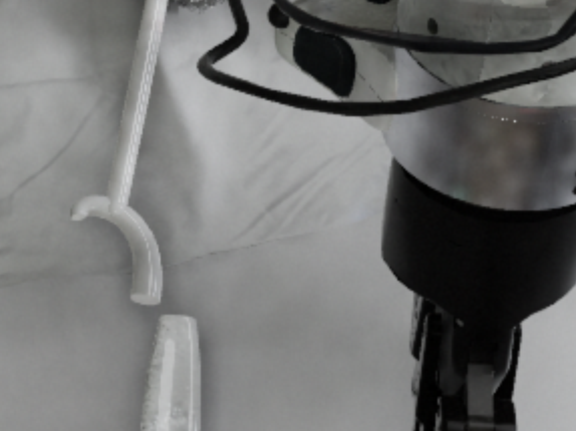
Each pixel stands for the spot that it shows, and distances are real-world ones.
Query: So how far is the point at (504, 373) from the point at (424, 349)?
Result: 0.04 meters.
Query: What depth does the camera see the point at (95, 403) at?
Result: 1.71 meters.
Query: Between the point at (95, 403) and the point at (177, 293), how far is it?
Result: 0.06 meters.
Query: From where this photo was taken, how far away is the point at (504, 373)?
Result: 1.53 meters.
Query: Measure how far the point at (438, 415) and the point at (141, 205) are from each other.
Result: 0.26 meters.
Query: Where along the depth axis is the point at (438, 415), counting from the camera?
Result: 1.53 meters.
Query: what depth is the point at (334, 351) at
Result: 1.71 meters.
